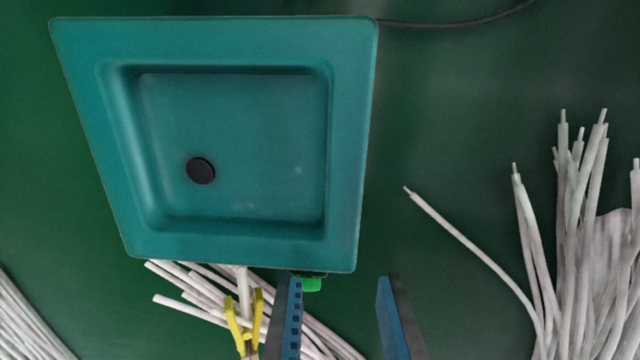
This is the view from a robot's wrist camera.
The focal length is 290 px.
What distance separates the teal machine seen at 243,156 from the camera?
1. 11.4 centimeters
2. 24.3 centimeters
1

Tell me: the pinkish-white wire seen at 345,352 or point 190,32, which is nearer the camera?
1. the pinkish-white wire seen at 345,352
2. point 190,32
2

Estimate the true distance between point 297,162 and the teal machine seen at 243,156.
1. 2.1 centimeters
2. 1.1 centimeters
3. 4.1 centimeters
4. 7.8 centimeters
1

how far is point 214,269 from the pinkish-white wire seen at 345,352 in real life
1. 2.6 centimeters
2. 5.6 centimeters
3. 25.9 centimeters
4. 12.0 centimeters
4

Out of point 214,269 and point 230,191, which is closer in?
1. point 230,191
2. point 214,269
1

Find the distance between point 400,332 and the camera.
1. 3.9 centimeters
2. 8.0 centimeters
2

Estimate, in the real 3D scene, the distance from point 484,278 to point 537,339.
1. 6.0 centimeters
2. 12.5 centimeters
1

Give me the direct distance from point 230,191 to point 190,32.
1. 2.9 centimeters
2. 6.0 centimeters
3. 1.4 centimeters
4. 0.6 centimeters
2

